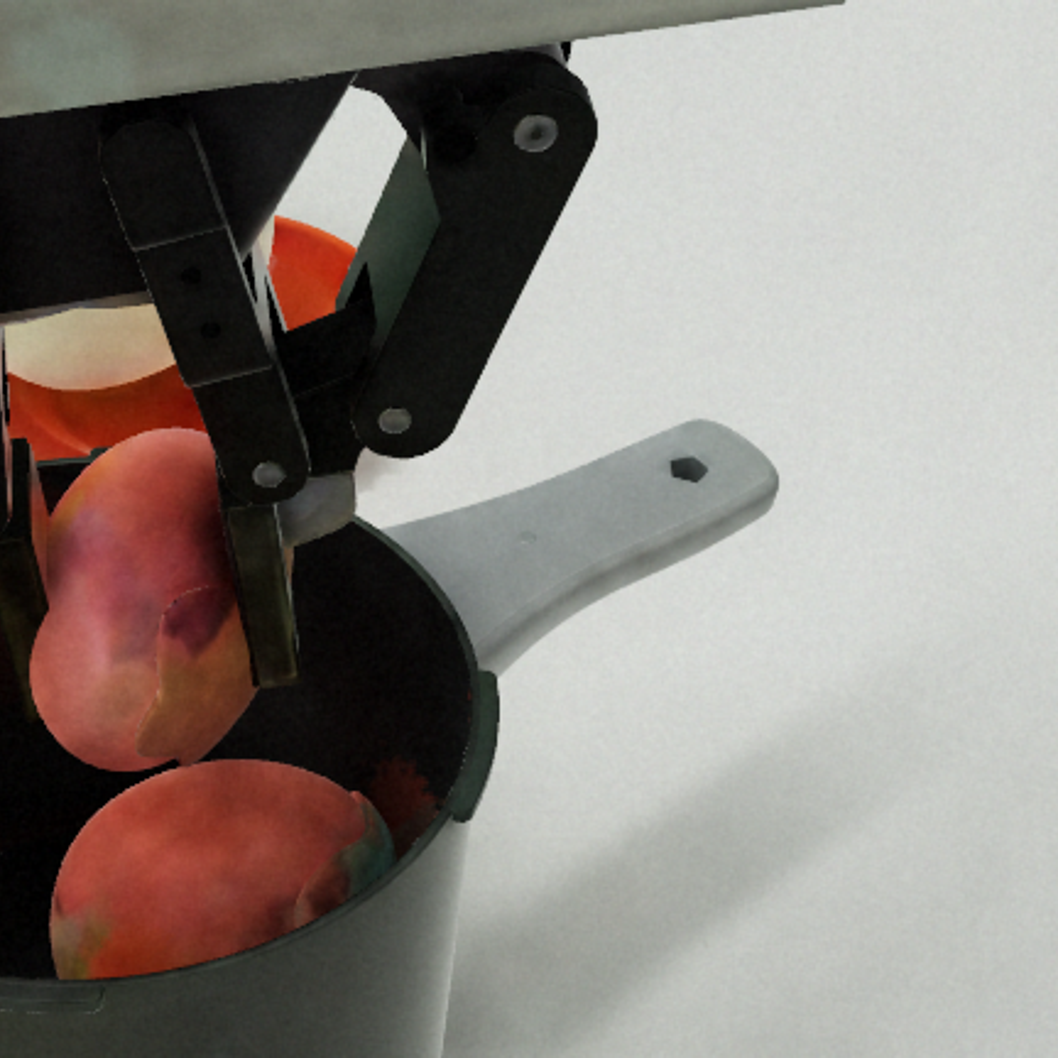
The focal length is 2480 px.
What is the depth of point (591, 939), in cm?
43.2
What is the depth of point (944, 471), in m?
0.515
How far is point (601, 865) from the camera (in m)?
0.444
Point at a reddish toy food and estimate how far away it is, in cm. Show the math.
Pixel: (170, 633)
Edges: (101, 455), (159, 763)
Span in pixels = √((159 − 101)² + (763 − 455)²) = 313 px
Real span ≈ 4.5 cm
Depth = focal length × real span / span in pixels = 2480 × 4.5 / 313 = 35.7 cm
